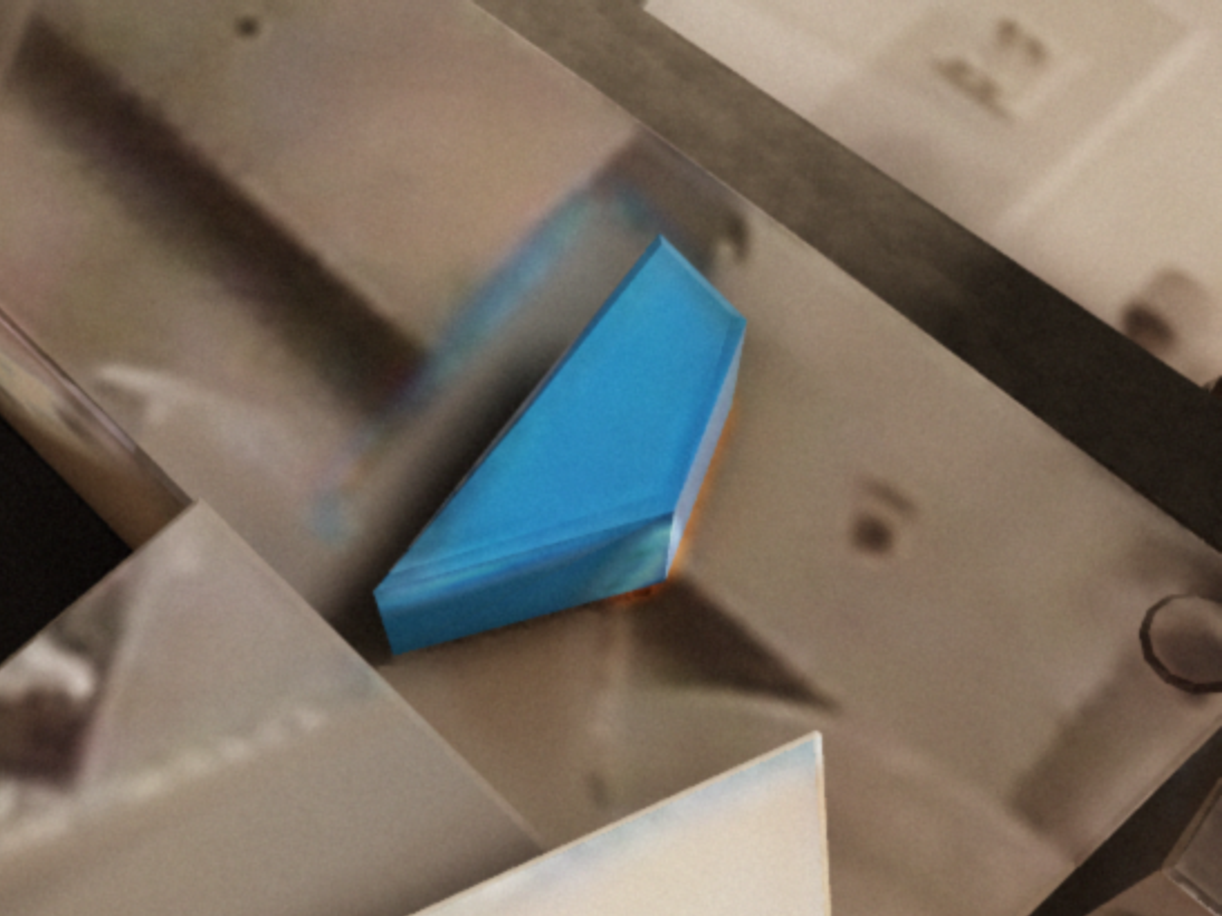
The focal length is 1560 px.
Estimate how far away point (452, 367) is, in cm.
18.5
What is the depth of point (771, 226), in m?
0.191
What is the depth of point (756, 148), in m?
0.308
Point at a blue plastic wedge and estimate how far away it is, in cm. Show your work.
Position in the image: (653, 383)
Opposite edges: (481, 632), (738, 310)
Span in the image = sqrt((738 - 481)**2 + (632 - 310)**2) = 412 px
Physical span ~ 4.3 cm
Depth = focal length * physical span / span in the image = 1560 * 4.3 / 412 = 16.3 cm
